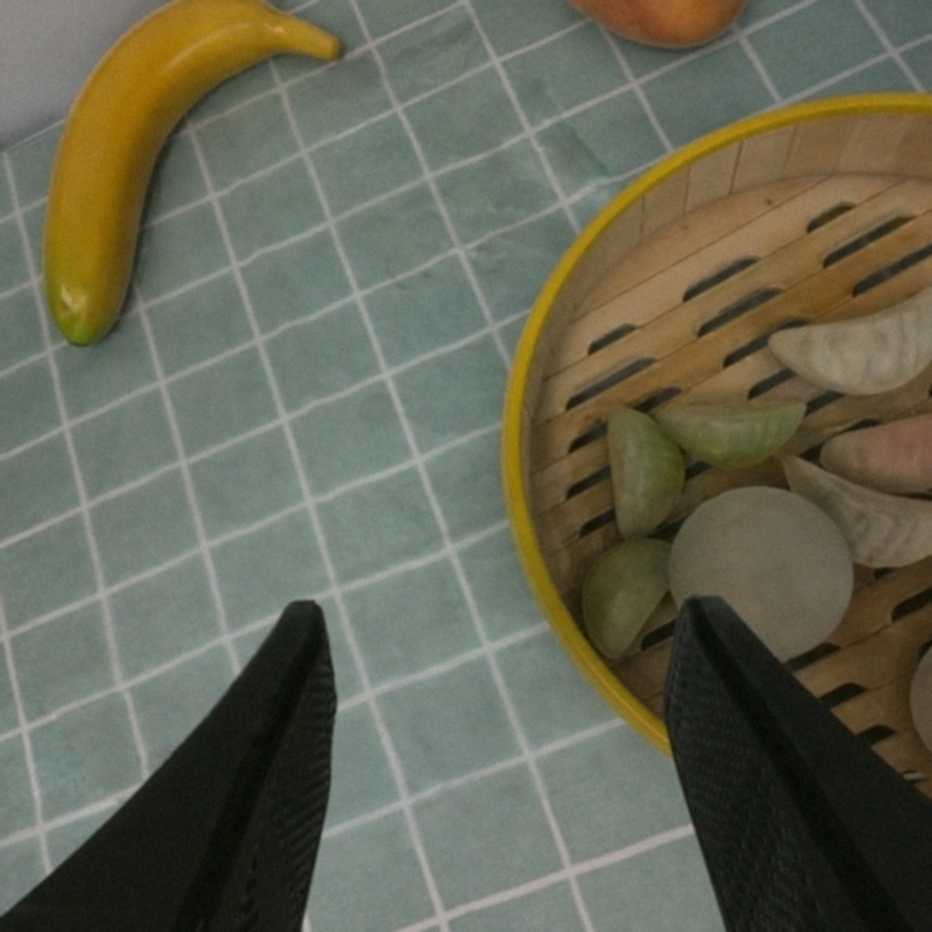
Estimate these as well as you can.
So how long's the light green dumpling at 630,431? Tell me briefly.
3.8 cm, roughly.

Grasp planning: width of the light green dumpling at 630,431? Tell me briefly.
About 2.3 cm.

